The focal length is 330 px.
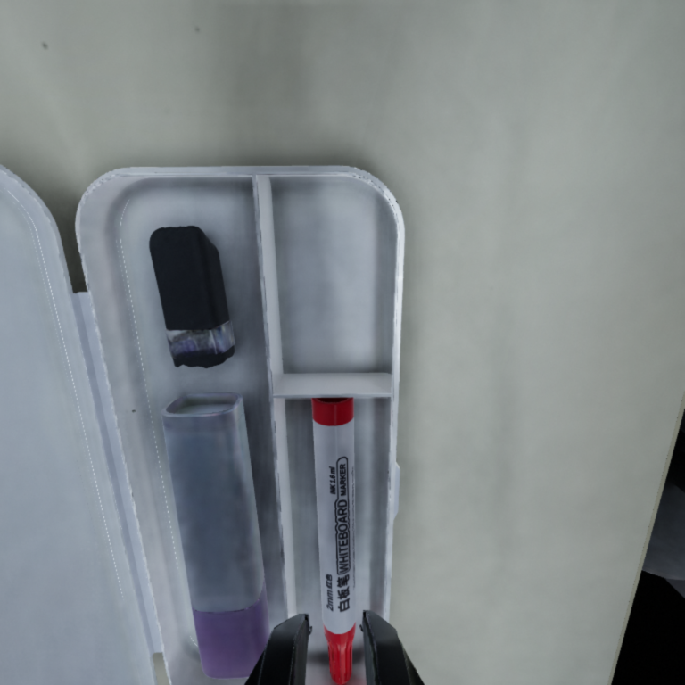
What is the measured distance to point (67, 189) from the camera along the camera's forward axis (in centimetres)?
10.1

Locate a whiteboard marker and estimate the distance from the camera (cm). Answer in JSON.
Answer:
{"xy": [324, 410], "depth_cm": 10.5}

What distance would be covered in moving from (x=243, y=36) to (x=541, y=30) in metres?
0.084

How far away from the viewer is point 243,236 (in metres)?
0.104

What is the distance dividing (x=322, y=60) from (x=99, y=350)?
0.105 meters

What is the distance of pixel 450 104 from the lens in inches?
3.82

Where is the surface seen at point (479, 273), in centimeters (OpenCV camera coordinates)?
(4.6, -2.3, 11.0)

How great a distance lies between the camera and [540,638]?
154mm

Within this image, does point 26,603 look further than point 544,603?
No

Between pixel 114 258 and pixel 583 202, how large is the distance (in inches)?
5.88

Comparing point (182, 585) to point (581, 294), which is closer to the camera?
point (581, 294)

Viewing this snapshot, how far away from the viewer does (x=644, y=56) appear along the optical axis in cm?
9.5

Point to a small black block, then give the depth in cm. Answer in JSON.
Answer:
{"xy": [202, 272], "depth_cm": 9.1}

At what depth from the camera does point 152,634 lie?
124 mm

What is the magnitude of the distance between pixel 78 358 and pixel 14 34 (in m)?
0.091

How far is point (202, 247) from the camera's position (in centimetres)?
9.1

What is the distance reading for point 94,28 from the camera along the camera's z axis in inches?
3.58

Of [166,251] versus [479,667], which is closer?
[166,251]

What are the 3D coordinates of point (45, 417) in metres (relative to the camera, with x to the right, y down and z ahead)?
(-0.083, 0.021, 0.092)
